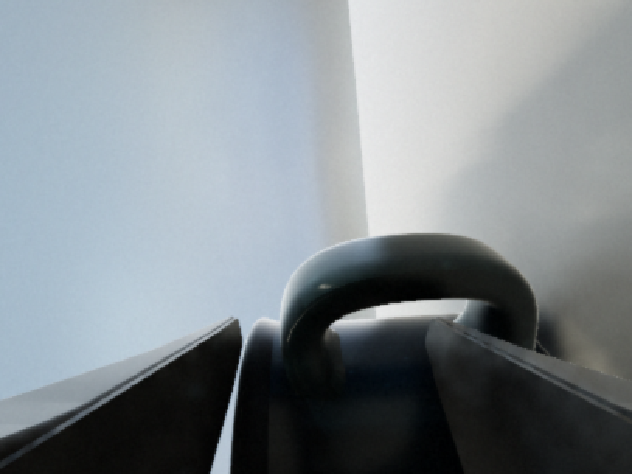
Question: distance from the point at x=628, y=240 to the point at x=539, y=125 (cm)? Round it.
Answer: Roughly 4 cm.

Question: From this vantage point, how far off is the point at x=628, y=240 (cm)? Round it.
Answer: That's 8 cm.

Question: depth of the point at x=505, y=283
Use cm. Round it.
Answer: The point at x=505, y=283 sits about 9 cm away.

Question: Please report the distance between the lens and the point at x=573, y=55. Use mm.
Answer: Roughly 88 mm from the viewpoint.

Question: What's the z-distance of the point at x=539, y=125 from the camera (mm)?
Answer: 104 mm from the camera.

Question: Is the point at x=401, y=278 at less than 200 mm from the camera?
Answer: yes

